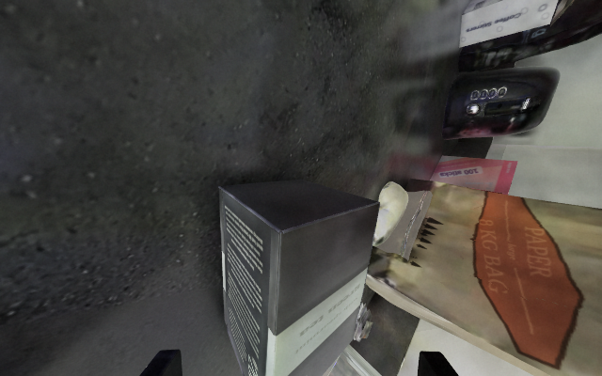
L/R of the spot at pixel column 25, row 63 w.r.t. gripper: left
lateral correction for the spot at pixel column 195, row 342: left
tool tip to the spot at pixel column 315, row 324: 3.3 cm
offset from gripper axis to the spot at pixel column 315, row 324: 0.9 cm to the right, 2.0 cm down
